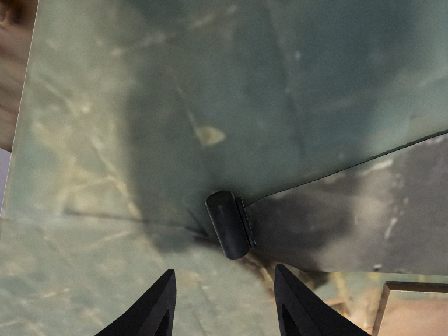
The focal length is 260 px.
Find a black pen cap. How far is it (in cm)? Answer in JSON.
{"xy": [237, 242], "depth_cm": 12.3}
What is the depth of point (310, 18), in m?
0.100
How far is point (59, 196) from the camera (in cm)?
12.9
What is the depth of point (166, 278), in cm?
9.8
